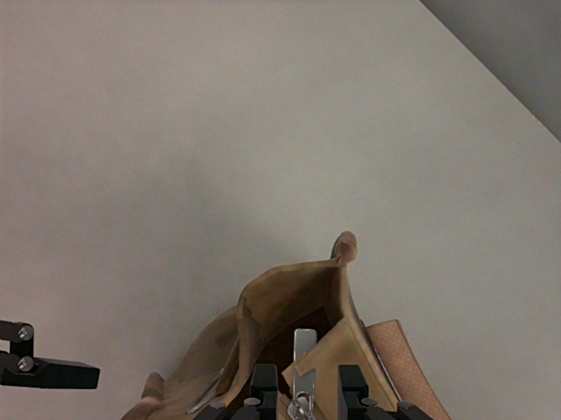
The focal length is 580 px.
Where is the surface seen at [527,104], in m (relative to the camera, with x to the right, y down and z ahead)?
(0.216, -0.093, 0.511)

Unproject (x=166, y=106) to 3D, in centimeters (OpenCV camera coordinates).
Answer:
(-9.1, -8.2, 46.3)

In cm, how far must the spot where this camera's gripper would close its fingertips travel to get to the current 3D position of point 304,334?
4.3

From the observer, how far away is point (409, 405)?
168 millimetres

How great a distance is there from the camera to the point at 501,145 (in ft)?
1.496

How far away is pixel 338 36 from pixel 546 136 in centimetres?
18.3

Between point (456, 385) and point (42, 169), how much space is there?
0.351 metres

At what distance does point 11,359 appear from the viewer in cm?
19.0

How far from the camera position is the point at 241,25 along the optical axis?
1.567 feet

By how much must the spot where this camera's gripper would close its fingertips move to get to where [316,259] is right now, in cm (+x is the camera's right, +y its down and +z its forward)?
(1.8, -2.4, 24.1)

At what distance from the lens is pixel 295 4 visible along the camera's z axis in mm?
481

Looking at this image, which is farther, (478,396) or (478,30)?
(478,30)

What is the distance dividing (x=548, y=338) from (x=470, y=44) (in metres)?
0.265

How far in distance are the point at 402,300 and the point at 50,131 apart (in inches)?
11.90

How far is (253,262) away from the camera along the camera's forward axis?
0.438m

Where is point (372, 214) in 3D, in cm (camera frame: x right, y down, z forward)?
(7.0, 0.4, 44.5)

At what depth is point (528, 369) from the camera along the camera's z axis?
42.1cm

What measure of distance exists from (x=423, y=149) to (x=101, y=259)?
0.261 metres

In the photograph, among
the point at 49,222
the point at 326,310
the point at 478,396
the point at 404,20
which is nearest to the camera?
the point at 326,310

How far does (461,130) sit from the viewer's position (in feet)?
1.504

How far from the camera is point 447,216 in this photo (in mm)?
444

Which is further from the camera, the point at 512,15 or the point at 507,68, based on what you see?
the point at 507,68

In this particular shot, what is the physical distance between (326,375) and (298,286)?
50 mm

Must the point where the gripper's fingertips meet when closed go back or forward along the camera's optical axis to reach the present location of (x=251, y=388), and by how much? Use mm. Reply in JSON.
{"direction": "back", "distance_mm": 19}

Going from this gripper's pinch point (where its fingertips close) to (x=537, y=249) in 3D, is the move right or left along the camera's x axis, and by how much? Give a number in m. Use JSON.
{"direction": "right", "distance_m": 0.185}

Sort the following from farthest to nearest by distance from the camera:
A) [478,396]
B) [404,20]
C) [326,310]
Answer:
1. [404,20]
2. [478,396]
3. [326,310]

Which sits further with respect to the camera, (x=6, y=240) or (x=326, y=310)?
(x=6, y=240)
